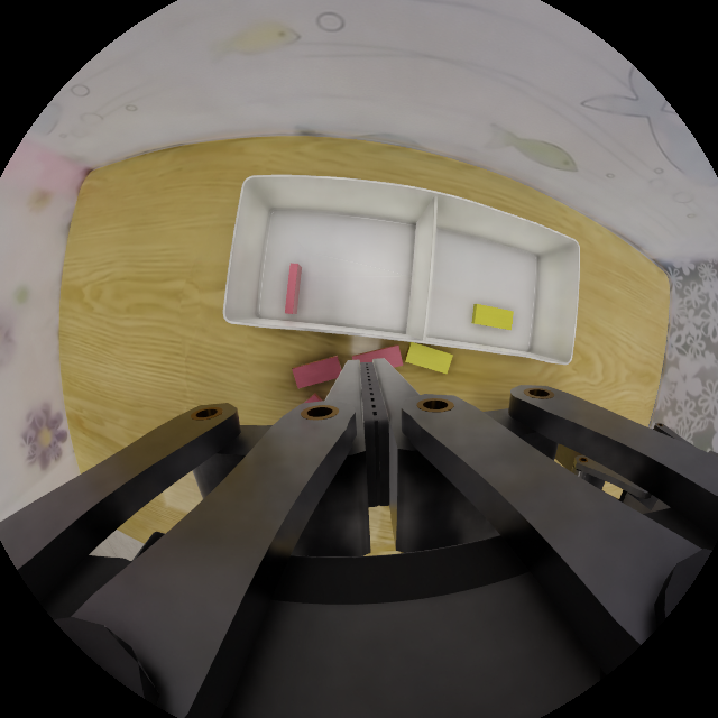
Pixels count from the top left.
Find the depth of the pink block at (331, 369). Reply in plain English. Answer: 26.0 cm, roughly.
Find the depth of the yellow block at (490, 318). Reply in plain English. Answer: 25.5 cm from the camera.
Are the camera and point (152, 205) separated by more than 10 cm? Return a boolean. Answer: True
Is point (235, 478) nearer to the camera than point (390, 160), or the other way round? Reply in plain English. Answer: Point (235, 478) is in front.
Quick one: depth of point (390, 303)? Reply in plain English. Answer: That's 25.7 cm.
Depth of point (490, 226) from the viewer? Reply in plain English. Answer: About 21.2 cm.
Point (515, 185) — depth? Reply in plain English. Answer: Roughly 24.2 cm from the viewpoint.
What's the distance to point (475, 394) from the camera position? Reply in plain English. Answer: Depth: 27.7 cm.
